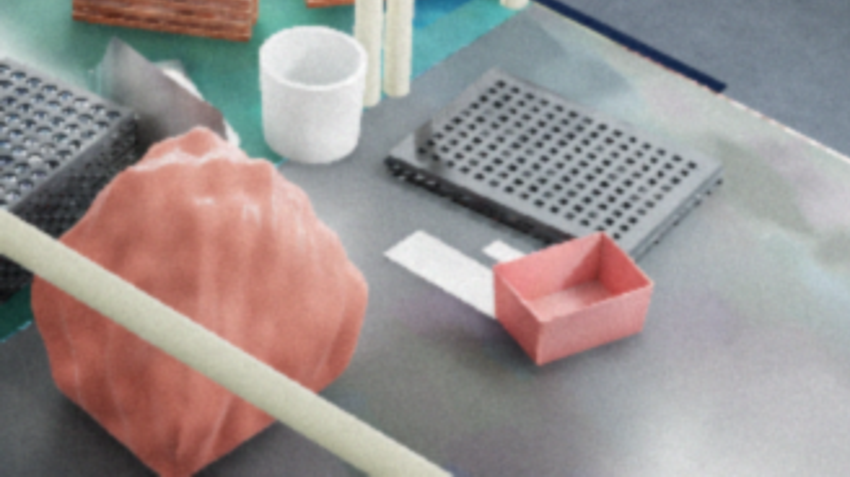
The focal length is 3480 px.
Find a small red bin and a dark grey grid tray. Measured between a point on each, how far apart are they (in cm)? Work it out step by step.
Small red bin: at (576, 278), depth ≈ 344.7 cm
Dark grey grid tray: at (579, 159), depth ≈ 359.8 cm
Gap across the image ≈ 11.0 cm
Depth gap = 359.8 - 344.7 = 15.1 cm
Distance = √(gap across the image² + depth gap²) = √(11.0² + 15.1²) = 18.7 cm
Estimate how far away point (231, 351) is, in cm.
242.9
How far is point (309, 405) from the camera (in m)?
2.388
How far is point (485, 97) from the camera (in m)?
3.677
